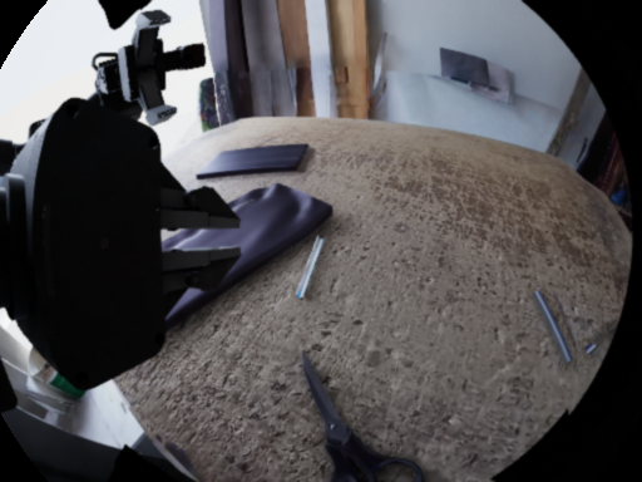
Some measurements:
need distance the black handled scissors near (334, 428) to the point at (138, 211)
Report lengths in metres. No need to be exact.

0.25 m

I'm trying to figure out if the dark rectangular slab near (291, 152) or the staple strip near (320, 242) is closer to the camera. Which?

the staple strip

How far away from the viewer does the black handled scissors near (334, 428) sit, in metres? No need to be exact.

0.20 m

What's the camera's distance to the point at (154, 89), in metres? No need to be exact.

0.23 m

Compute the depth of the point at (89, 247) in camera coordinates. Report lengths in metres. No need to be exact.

0.05 m

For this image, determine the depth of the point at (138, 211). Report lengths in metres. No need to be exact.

0.06 m

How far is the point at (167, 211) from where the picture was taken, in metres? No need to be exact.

0.09 m

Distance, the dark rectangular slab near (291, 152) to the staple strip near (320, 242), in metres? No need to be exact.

0.38 m

